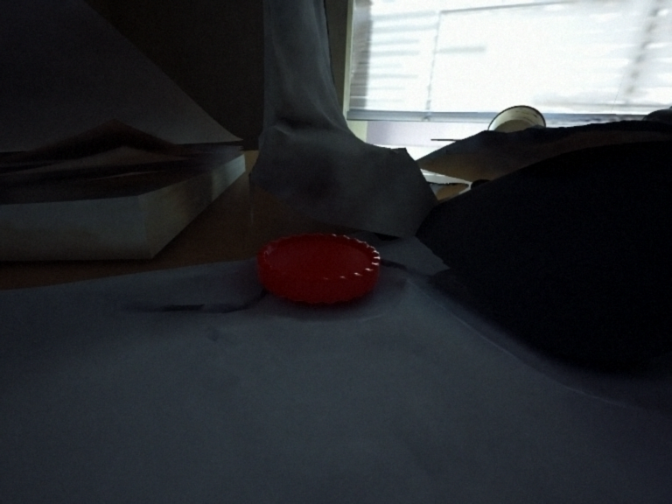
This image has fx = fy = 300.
How far from the camera would you say the red disc at x=300, y=259 is? Answer: 78 mm.
How far is the red disc at x=300, y=259 from the spot at pixel x=250, y=48? Answer: 852 mm.
What distance is there between the spot at pixel x=62, y=76 and the spot at pixel x=490, y=275? Answer: 139 mm.
So how far is the spot at pixel x=414, y=312 from the spot at pixel x=625, y=262? Answer: 49 mm.
How far back from the lens is the spot at pixel x=132, y=214? Answer: 83 mm.
